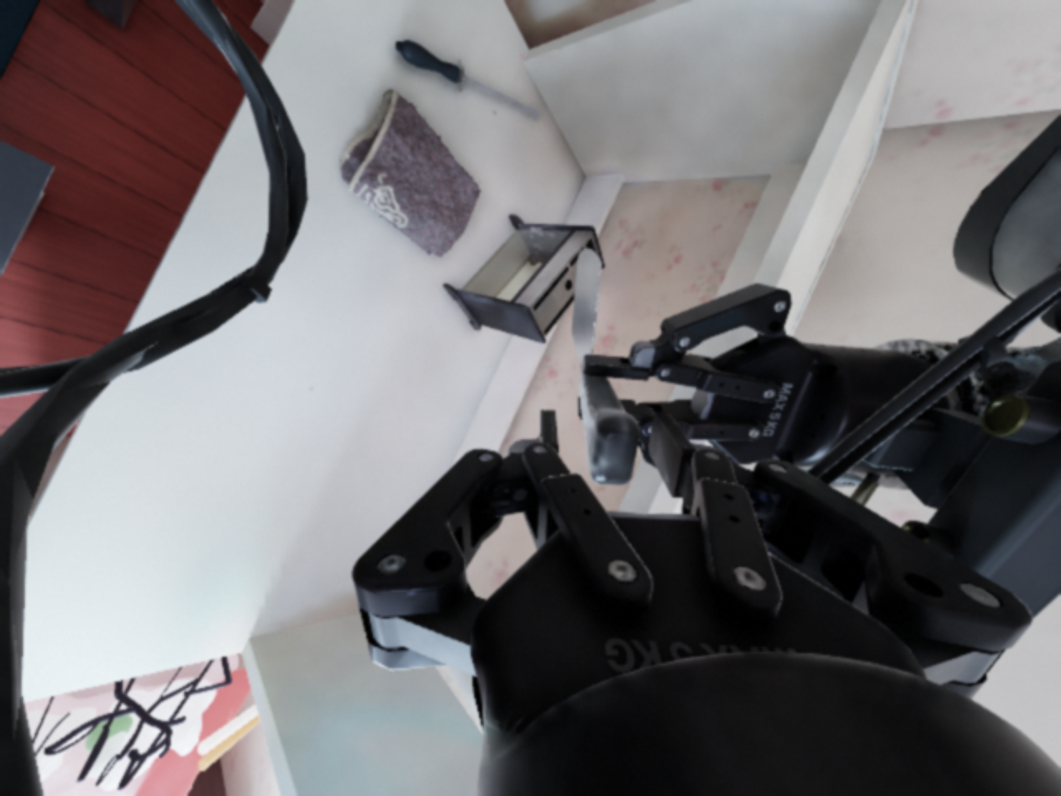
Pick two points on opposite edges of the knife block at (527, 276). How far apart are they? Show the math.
True size ~ 27.6 cm
Edge pixels: (477, 330), (577, 225)
Apparent size = sqrt((577 - 477)**2 + (330 - 225)**2) = 145 px
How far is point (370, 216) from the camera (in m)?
0.54
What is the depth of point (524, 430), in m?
0.80
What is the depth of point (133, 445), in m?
0.43
